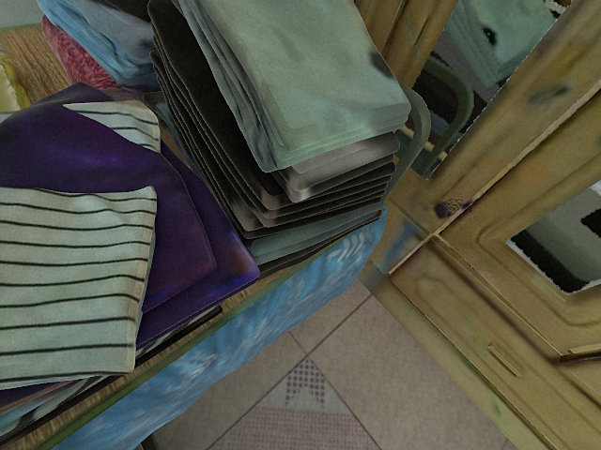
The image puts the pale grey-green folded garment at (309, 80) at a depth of 256 mm.
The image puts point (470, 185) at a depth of 503 mm.
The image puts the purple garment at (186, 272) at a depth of 273 mm.
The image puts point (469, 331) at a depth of 662 mm.
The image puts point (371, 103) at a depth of 303 mm.
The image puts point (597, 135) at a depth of 358 mm.
